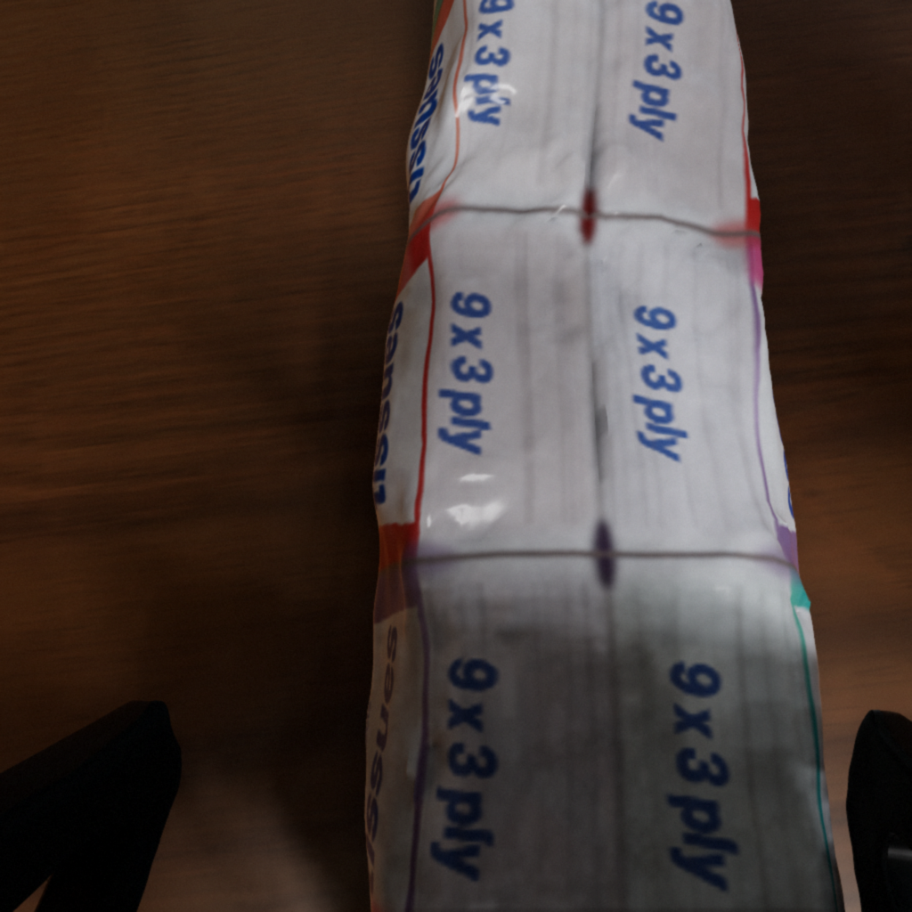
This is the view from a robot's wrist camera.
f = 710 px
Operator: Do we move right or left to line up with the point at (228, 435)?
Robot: Left.
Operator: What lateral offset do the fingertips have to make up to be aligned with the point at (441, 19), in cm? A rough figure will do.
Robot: Something like 1 cm to the left.
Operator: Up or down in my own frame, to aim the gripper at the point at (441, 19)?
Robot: The gripper should go up.
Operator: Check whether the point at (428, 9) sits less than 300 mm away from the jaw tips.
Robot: yes
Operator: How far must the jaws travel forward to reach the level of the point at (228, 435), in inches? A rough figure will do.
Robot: 4 in forward.
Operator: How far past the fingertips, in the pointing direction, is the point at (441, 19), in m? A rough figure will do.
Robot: 0.08 m along the approach axis.
